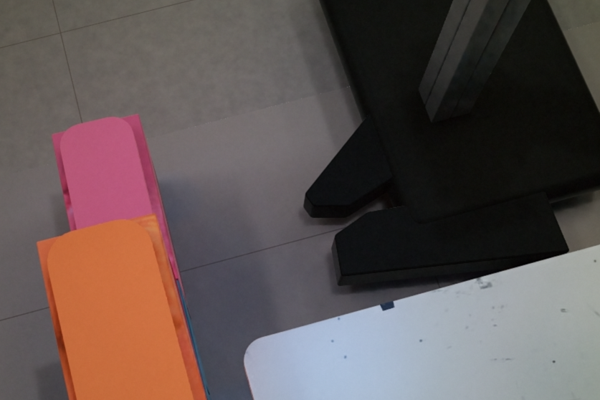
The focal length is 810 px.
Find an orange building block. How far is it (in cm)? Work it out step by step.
Pixel: (133, 319)
Edges: (62, 369), (189, 336)
Span in pixels = √((189 - 62)² + (369 - 336)²) = 131 px
True span ≈ 15.3 cm
Distance from the camera = focal length · true span / span in pixels = 810 · 15.3 / 131 = 94.6 cm
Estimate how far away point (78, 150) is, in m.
1.327
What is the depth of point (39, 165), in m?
1.690
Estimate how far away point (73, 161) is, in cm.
132.1
